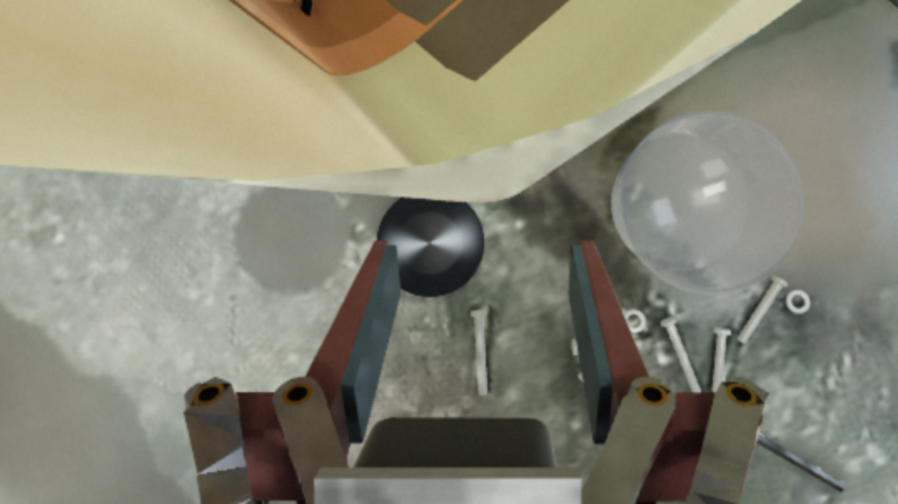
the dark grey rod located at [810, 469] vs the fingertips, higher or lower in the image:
lower
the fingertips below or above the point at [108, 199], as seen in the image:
below
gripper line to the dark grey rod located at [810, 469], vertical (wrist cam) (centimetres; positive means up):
-10.9
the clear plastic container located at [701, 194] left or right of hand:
right
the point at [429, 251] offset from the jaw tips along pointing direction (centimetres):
4.9
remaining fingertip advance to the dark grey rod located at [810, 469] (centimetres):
0.6
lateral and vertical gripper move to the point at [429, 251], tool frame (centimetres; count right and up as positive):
-2.5, -2.8
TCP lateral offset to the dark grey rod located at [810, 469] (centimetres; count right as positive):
+13.6
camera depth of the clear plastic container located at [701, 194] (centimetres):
25.3
